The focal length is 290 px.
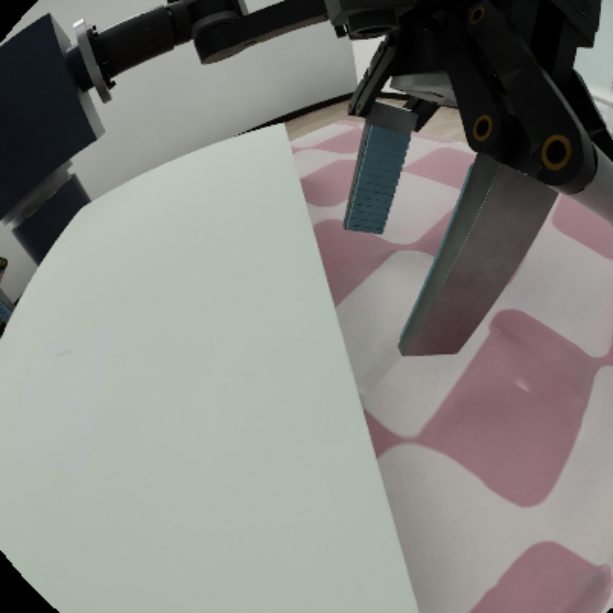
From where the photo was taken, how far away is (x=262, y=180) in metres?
0.144

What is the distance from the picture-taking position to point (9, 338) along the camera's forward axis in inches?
4.80

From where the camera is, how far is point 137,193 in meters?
0.193

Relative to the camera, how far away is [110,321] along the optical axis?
0.328 feet

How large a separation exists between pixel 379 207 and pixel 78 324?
6.52 inches

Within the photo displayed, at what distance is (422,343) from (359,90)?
0.424 feet

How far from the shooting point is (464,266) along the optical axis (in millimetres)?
63

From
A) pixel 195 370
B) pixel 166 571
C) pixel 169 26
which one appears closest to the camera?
pixel 166 571

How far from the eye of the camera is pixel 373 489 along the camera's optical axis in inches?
1.92

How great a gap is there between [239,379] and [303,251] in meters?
0.048

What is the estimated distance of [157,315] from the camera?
0.095 m

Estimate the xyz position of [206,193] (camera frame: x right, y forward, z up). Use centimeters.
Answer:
(-5.9, 15.1, 6.4)

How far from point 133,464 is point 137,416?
1.5 centimetres

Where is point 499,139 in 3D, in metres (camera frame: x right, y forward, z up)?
(0.035, 0.039, 0.031)

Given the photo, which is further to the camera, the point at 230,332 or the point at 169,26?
the point at 169,26

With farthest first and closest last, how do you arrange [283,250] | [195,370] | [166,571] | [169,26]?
[169,26] > [283,250] > [195,370] > [166,571]

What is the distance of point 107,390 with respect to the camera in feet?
0.259

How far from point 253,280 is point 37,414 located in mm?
112

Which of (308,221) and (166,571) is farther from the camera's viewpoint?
(308,221)

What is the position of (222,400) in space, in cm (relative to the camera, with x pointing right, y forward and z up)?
(-2.2, 6.9, -2.4)

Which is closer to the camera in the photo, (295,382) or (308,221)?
(295,382)

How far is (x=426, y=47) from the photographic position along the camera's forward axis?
0.063 m

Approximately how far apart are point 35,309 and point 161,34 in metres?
0.428
